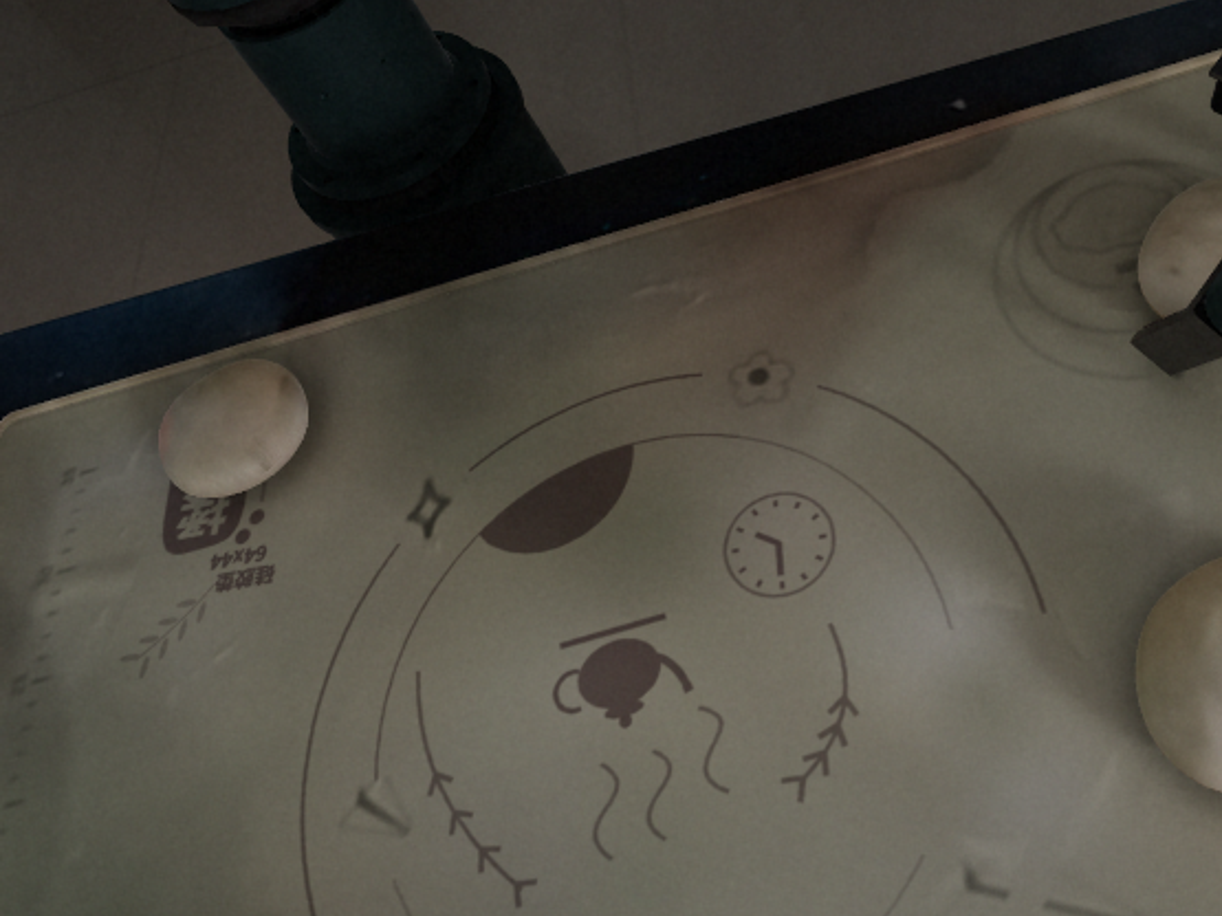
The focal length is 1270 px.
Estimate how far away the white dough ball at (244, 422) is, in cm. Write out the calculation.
Physical size ≈ 6.3 cm
Endpoints: (164, 468), (302, 389)
Size in pixels = √((302 − 164)² + (468 − 389)²) = 159 px
Depth = focal length × physical size / size in pixels = 1270 × 6.3 / 159 = 50.3 cm
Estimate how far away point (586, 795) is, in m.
0.411
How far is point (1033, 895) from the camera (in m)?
0.356
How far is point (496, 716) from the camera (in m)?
0.437
